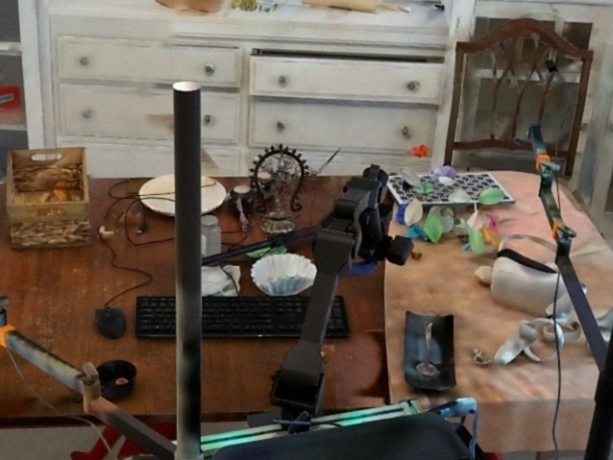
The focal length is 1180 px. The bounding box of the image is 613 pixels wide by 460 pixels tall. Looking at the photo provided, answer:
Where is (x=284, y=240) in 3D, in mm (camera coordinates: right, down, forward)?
(-51, 25, 2786)

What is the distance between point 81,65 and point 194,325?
269.0cm

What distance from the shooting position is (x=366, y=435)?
1875 millimetres

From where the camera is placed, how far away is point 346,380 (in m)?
2.383

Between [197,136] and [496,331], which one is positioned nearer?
[197,136]

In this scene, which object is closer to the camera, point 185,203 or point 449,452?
point 185,203

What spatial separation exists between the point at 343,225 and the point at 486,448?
566mm

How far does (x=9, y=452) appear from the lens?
3.271 metres

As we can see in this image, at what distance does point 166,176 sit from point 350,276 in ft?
2.030

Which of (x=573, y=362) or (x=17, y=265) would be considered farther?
(x=17, y=265)

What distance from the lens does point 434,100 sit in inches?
159.73

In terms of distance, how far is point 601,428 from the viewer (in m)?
1.648

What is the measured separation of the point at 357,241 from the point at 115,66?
2117mm

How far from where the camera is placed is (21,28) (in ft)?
13.237

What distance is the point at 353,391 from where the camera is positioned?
235.3cm

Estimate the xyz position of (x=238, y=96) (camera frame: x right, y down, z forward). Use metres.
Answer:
(-0.238, -0.468, 4.143)

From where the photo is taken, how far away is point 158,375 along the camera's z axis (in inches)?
92.74
